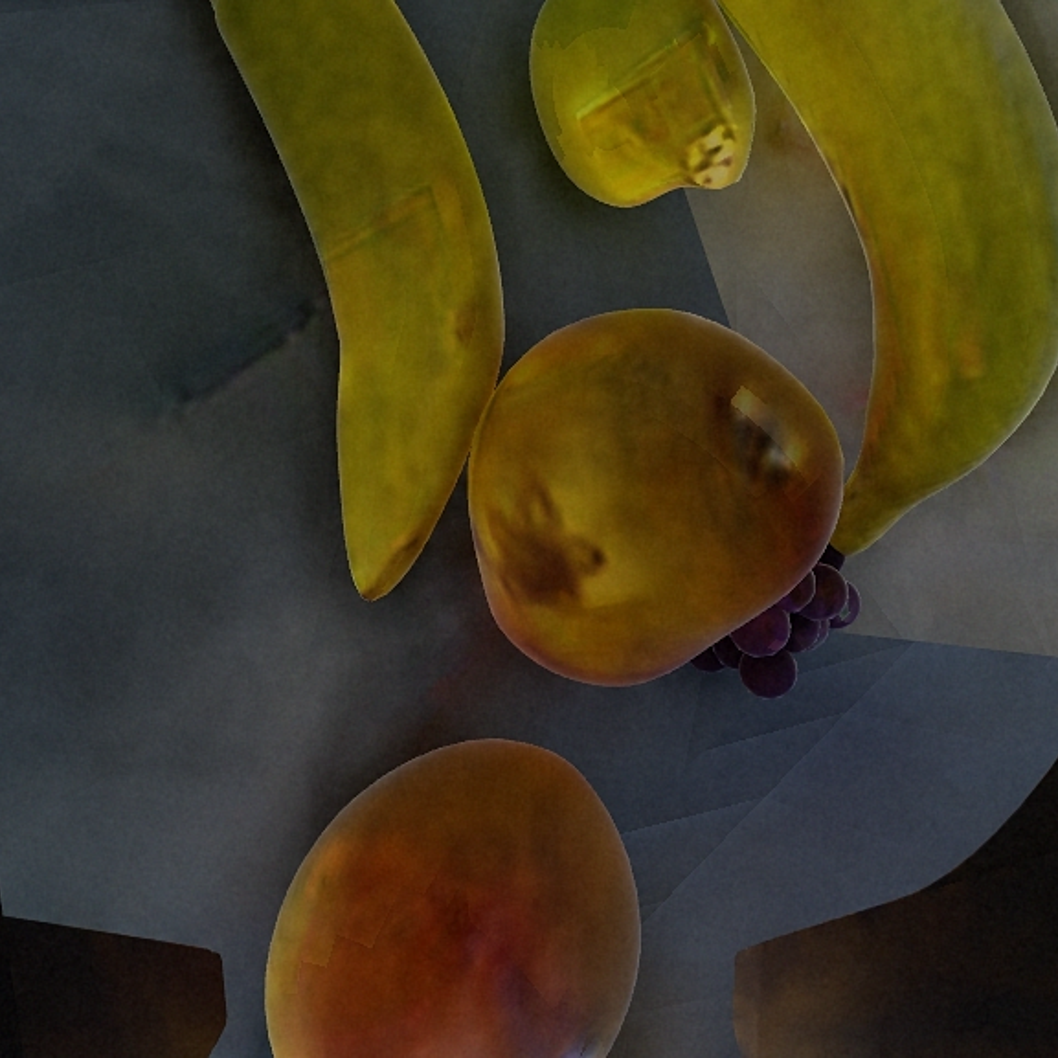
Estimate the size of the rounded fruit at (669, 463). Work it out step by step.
Real span ~ 7.1 cm
Opposite edges: (484, 587), (797, 379)
Span in the image = sqrt((797 - 484)**2 + (587 - 379)**2) = 376 px
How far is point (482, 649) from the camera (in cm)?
19.1
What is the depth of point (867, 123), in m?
0.147
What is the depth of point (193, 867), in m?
0.153
